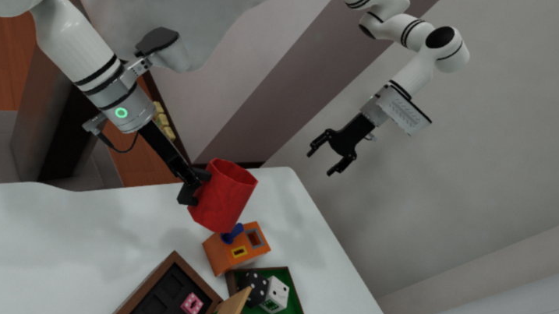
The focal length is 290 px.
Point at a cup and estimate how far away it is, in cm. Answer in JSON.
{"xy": [215, 205], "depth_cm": 48.4}
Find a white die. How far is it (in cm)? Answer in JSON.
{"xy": [281, 294], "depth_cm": 59.9}
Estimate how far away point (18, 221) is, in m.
0.45
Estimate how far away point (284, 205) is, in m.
0.90
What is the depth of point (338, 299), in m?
0.78
